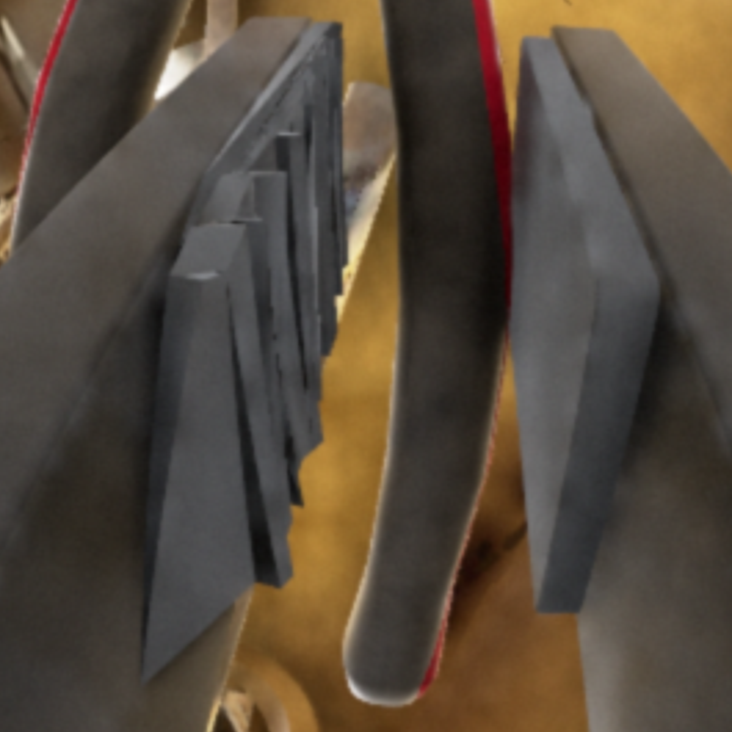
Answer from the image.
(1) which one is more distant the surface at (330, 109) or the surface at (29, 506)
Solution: the surface at (330, 109)
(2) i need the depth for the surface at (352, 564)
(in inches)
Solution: approx. 6.7 inches
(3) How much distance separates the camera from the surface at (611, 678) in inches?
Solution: approx. 1.6 inches
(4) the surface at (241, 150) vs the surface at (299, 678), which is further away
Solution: the surface at (299, 678)
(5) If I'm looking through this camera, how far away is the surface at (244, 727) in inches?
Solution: approx. 6.3 inches
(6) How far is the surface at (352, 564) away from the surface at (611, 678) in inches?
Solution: approx. 5.2 inches
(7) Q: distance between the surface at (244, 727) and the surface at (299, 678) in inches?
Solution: approx. 0.7 inches
